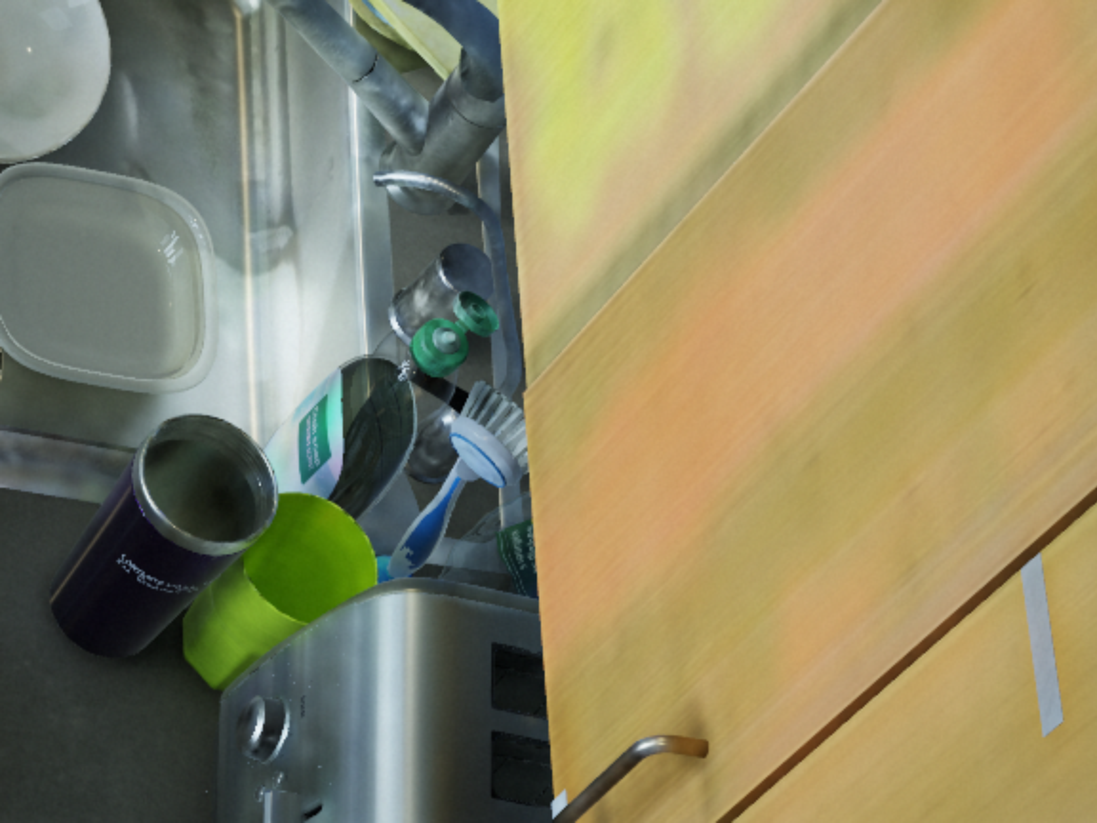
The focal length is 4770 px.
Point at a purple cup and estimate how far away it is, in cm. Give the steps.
Position in the image: (168, 534)
Edge pixels: (112, 489), (209, 586)
Apparent size = √((209 − 112)² + (586 − 489)²) = 137 px
Real size ≈ 7.7 cm
Depth = focal length × real size / apparent size = 4770 × 7.7 / 137 = 268.1 cm
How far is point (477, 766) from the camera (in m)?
2.561
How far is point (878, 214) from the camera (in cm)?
206.1
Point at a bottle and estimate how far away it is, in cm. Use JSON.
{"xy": [372, 429], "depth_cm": 270.9}
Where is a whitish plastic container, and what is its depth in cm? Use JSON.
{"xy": [122, 317], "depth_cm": 298.7}
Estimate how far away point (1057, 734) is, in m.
1.863
